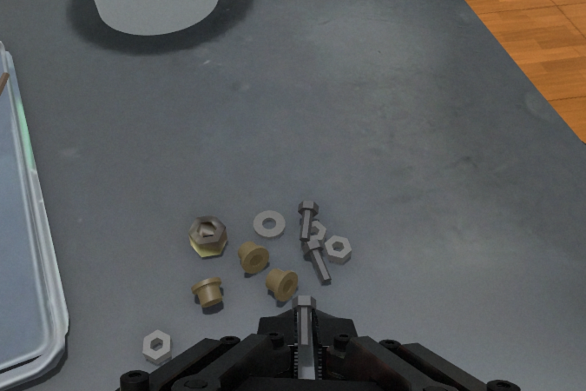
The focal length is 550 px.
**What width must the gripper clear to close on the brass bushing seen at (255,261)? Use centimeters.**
1.4 centimeters

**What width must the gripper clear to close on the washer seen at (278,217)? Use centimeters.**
1.6 centimeters

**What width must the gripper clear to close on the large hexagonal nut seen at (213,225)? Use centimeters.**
1.8 centimeters

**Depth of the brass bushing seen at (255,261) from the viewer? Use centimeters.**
25.9 centimeters

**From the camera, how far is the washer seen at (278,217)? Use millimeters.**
277 millimeters

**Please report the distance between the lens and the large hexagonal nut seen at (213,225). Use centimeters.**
26.6 centimeters

